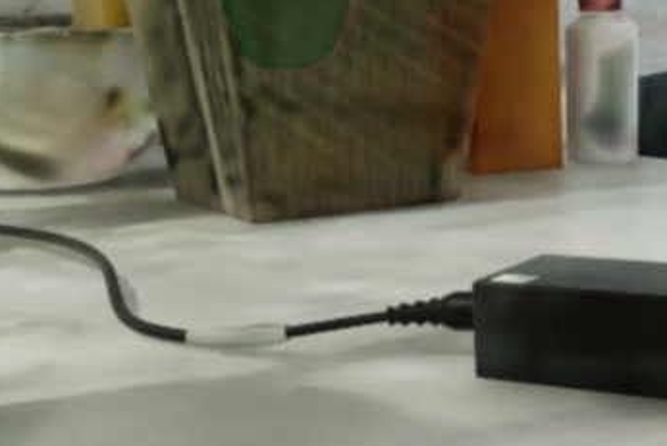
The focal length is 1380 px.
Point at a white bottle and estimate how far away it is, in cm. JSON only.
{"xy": [604, 112], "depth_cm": 93.9}
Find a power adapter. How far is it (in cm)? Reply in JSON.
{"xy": [648, 333], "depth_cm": 39.2}
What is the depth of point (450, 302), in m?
0.444
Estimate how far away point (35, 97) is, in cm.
84.6
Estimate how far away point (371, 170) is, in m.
0.764
